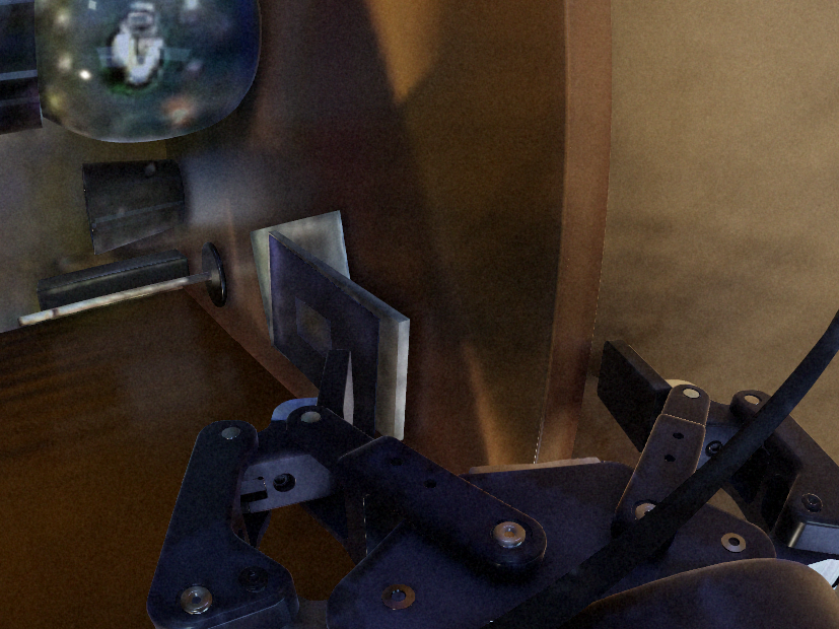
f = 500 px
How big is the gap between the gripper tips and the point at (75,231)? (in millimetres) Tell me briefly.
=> Estimated at 349 millimeters.
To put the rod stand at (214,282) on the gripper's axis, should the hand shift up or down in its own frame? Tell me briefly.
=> The gripper should go down.
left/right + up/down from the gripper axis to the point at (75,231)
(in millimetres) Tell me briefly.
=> Move 284 millimeters left and 12 millimeters up.
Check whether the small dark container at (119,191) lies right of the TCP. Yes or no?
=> no
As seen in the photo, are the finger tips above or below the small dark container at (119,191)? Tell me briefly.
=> The finger tips appear below the small dark container at (119,191) in the photo.
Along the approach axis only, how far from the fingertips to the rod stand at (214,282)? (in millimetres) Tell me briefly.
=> Around 141 millimeters forward.
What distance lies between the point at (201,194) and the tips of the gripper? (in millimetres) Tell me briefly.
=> About 228 millimeters straight-line.
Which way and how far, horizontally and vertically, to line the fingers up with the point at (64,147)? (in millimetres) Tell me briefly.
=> I'd say 286 millimeters left and 82 millimeters up.
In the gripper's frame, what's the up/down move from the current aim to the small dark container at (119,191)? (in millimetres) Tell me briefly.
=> About 45 millimeters up.
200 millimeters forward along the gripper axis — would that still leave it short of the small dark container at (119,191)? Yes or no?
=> no
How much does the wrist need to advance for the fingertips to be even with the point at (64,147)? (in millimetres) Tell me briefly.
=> Around 200 millimeters forward.
